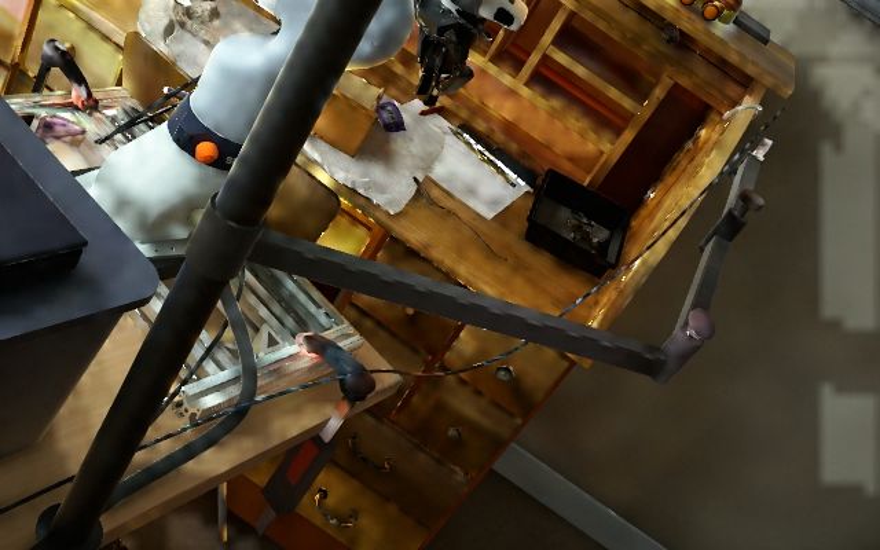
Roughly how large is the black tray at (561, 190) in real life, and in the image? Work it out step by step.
True span ≈ 17.4 cm
Edge pixels: (532, 202), (622, 247)
Apparent span = √((622 - 532)² + (247 - 202)²) = 101 px
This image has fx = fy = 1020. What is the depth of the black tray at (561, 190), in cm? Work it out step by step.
Distance = focal length · true span / apparent span = 1020 · 17.4 / 101 = 175.7 cm
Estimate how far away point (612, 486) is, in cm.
241.1
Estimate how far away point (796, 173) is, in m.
1.968
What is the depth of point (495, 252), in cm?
166.3
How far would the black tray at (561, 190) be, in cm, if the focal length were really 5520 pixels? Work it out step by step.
Distance = focal length · true span / apparent span = 5520 · 17.4 / 101 = 951.0 cm
